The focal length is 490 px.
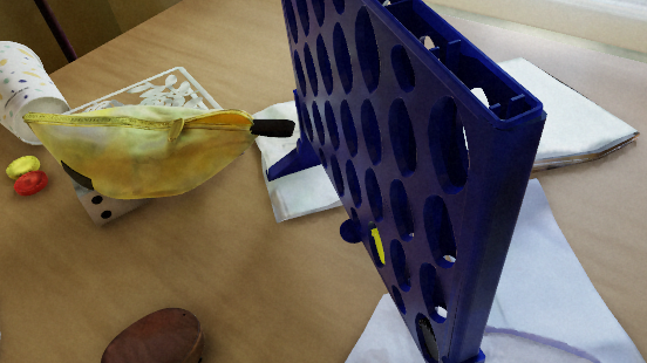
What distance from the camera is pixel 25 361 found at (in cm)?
37.2

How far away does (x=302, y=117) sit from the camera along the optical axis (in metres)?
0.429

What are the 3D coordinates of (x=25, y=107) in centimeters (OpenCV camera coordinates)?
(-31.3, -7.8, 52.1)

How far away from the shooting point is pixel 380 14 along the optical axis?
18.6cm

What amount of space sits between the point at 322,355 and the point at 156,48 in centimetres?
51.4

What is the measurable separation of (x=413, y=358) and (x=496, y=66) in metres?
0.244

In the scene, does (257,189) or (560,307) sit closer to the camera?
(560,307)

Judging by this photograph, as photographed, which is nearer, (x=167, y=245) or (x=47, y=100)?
(x=167, y=245)

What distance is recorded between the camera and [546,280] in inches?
14.43

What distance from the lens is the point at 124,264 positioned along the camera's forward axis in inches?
16.78

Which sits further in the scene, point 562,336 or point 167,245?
point 167,245

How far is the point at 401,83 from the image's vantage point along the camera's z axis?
0.631ft

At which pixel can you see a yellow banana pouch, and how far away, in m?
[172,155], 0.429 m

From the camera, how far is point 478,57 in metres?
0.156

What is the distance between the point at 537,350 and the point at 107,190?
1.202 ft

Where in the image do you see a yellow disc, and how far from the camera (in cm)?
(13, 169), 52.6 cm

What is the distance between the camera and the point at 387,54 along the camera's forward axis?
19.4 cm

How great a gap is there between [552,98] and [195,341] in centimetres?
41.6

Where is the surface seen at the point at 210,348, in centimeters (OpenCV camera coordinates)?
(-8.3, 12.3, 36.2)

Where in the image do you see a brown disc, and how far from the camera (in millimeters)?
[144, 350], 336 millimeters
